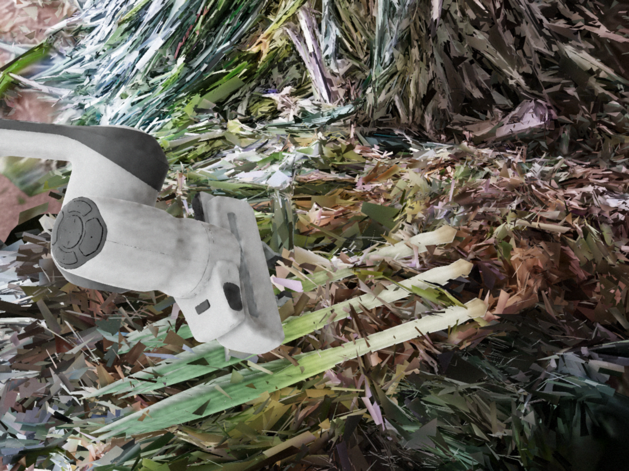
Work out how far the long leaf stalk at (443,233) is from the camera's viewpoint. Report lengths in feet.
2.4 feet
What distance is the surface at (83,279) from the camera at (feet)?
1.9 feet
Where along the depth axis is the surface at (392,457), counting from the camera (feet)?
2.2 feet
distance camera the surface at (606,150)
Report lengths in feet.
4.4 feet
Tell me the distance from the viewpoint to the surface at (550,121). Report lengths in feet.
4.5 feet
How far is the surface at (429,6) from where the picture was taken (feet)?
4.0 feet
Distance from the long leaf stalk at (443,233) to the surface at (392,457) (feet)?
0.9 feet
